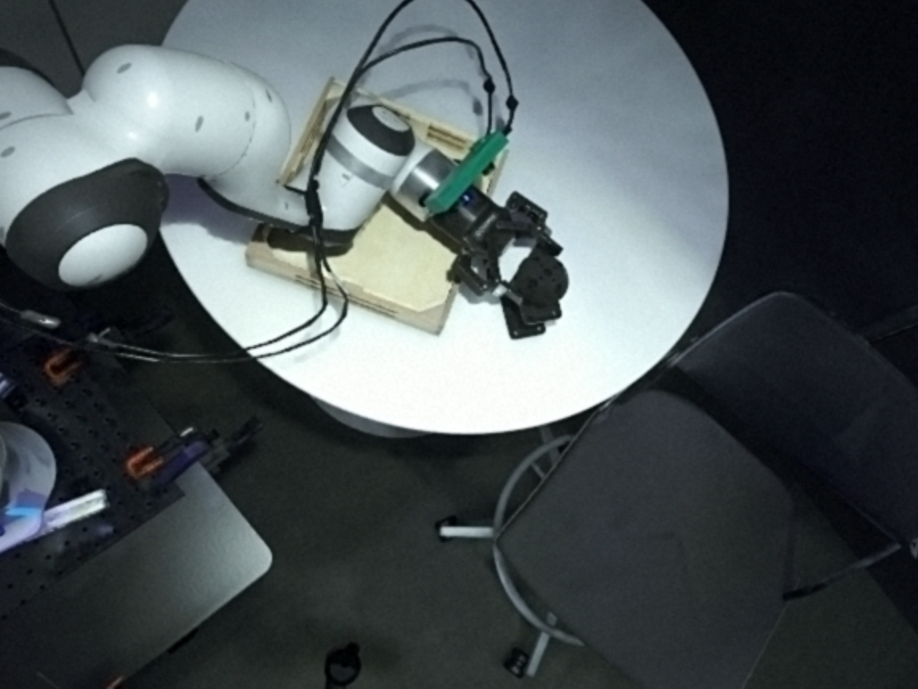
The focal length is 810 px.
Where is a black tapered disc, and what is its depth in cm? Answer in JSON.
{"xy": [532, 274], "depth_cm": 108.0}
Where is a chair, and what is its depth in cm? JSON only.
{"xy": [713, 530], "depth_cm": 151.3}
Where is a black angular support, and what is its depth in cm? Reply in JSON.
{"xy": [517, 323], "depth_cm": 120.9}
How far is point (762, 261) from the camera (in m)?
2.059
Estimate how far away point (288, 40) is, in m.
1.236
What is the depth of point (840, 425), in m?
1.308
